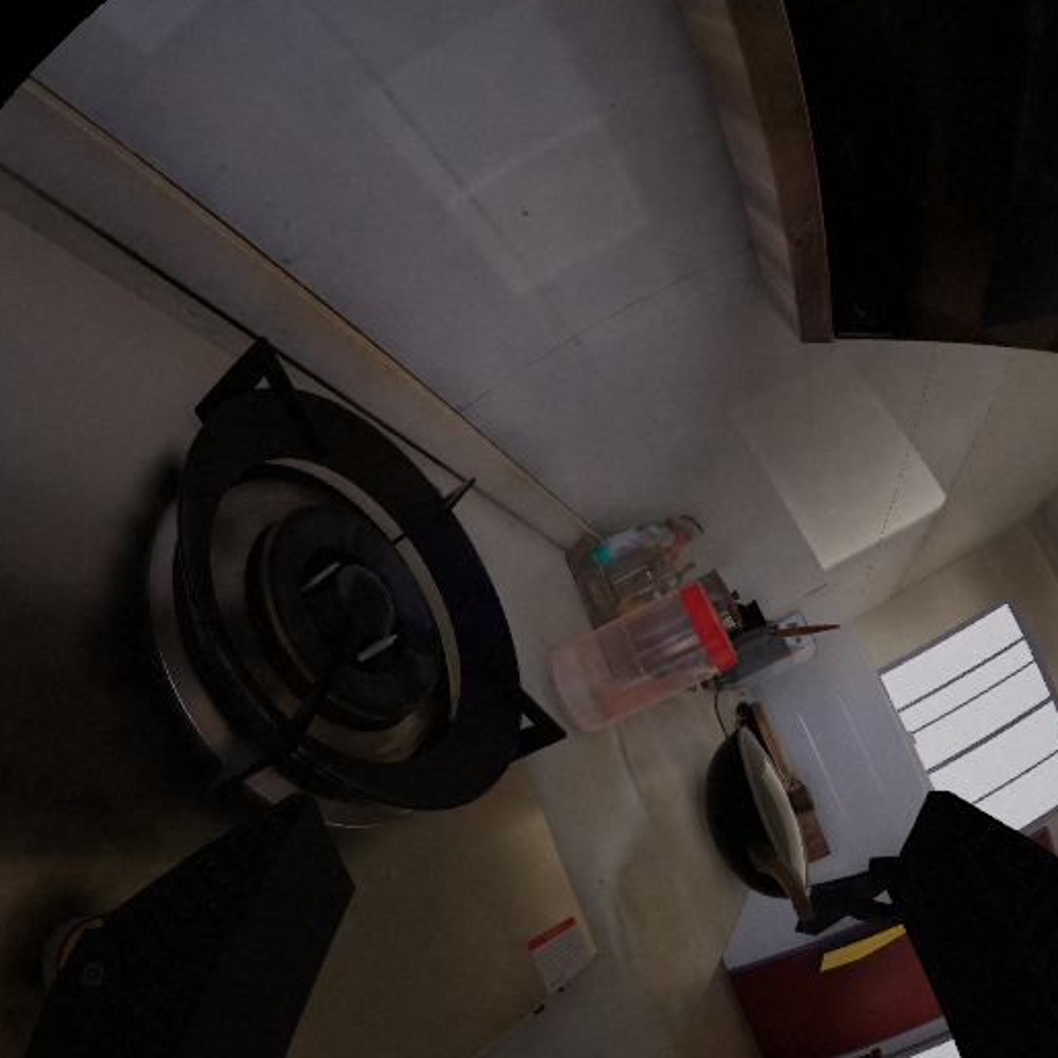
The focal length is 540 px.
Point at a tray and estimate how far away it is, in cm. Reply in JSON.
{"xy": [580, 551], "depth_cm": 80.0}
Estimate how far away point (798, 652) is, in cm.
191.7
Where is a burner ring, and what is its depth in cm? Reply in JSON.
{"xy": [319, 537], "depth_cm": 26.1}
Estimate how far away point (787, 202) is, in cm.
31.4
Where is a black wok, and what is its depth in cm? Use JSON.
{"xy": [732, 783], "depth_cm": 77.2}
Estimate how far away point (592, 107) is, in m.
0.271
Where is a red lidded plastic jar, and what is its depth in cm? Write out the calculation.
Location: (644, 648)
Endpoints: (558, 700), (695, 631)
Size in pixels = √((695 - 558)² + (700 - 631)²) = 153 px
Real size ≈ 15.6 cm
Distance = focal length · real size / size in pixels = 540 · 15.6 / 153 = 55.1 cm
